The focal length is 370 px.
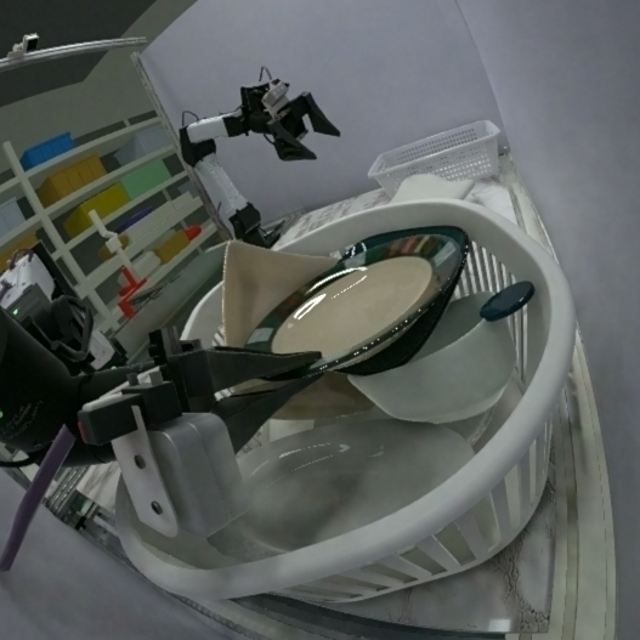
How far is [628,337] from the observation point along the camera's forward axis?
0.489 ft

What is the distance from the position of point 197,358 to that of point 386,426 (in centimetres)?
20.9

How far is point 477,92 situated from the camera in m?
0.87

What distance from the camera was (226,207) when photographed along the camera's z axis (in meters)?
1.05

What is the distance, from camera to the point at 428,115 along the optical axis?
0.97 metres

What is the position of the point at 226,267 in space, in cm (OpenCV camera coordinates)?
(-9.9, -5.4, 38.2)

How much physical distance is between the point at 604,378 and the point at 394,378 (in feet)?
0.56

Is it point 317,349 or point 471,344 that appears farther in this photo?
point 317,349

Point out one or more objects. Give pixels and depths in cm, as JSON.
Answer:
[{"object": "white rectangular basket", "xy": [490, 148], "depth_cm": 73.2}, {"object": "white laundry basket", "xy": [522, 411], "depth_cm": 13.0}, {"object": "beige plate", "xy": [388, 273], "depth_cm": 37.4}, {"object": "pale green dish", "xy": [419, 390], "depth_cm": 26.8}]

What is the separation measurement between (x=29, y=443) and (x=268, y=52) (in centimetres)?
127.7

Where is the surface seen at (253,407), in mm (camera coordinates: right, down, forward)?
(-39, 51, 209)

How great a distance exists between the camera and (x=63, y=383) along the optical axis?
0.16m

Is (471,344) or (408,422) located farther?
(408,422)

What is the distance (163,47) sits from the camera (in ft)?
3.58

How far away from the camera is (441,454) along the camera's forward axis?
259 mm

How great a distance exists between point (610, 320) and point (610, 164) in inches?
4.53

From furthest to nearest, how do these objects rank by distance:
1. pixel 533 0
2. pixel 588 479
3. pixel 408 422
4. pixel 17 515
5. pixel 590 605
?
pixel 408 422, pixel 588 479, pixel 590 605, pixel 533 0, pixel 17 515

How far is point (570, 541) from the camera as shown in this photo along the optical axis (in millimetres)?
202
